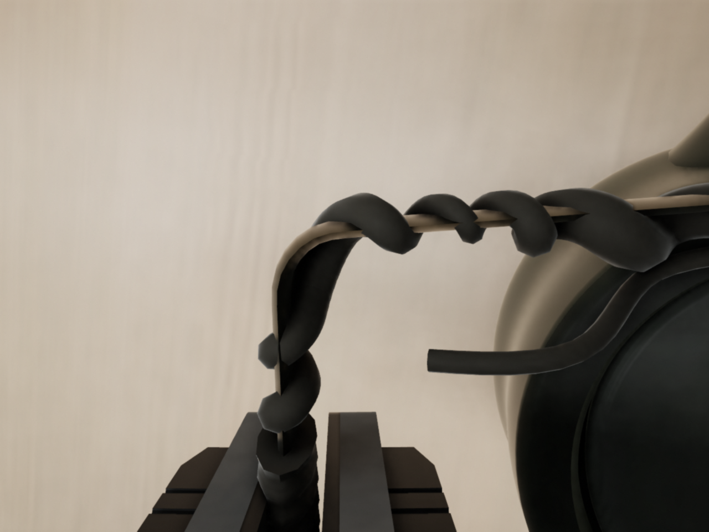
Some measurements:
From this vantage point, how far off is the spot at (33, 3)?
222 mm
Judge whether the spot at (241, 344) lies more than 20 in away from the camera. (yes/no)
no
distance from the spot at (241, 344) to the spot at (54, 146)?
116 mm
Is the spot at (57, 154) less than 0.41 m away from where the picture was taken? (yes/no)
yes
